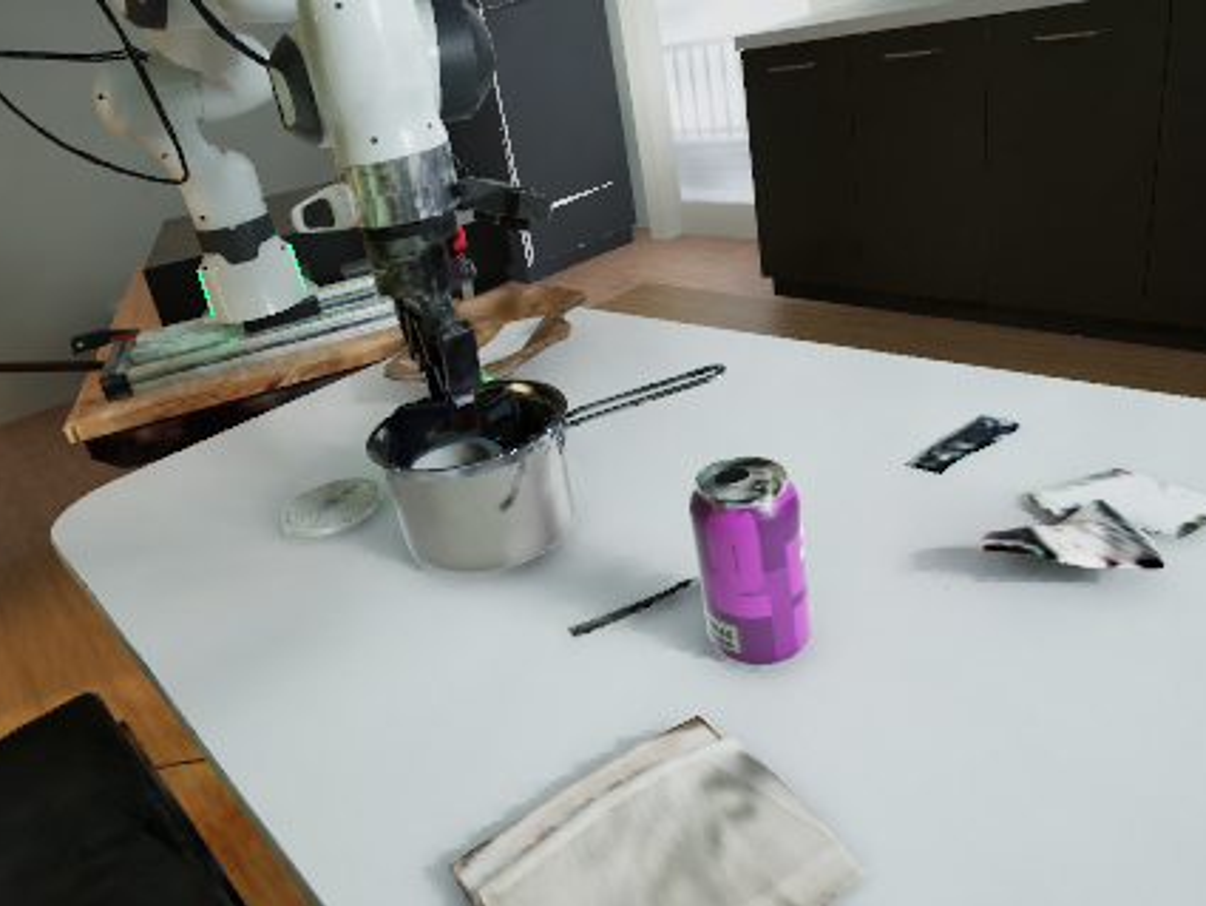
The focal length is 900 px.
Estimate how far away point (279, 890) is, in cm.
142.1
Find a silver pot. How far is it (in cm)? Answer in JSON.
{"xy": [475, 518], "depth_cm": 70.8}
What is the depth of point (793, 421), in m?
0.86
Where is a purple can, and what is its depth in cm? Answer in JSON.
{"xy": [747, 629], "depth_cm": 55.6}
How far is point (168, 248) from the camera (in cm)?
181.1
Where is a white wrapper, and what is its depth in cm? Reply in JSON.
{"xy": [1147, 506], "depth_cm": 61.9}
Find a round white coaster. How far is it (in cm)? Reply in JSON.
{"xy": [356, 495], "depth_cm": 90.3}
